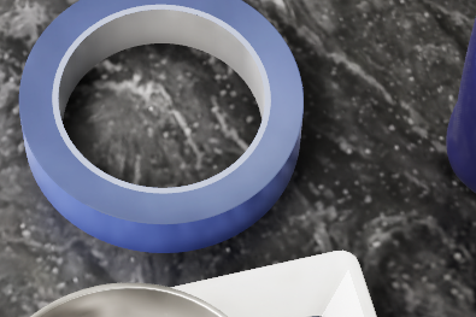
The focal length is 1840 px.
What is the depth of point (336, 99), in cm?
71.0
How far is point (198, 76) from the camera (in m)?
0.71
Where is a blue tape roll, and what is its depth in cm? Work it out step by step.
Location: (103, 35)
Edge pixels: (20, 115), (302, 115)
Span in the image = 302 - 20 = 282 px
True span ≈ 10.4 cm
Depth = focal length × true span / span in the image = 1840 × 10.4 / 282 = 67.9 cm
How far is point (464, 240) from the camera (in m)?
0.68
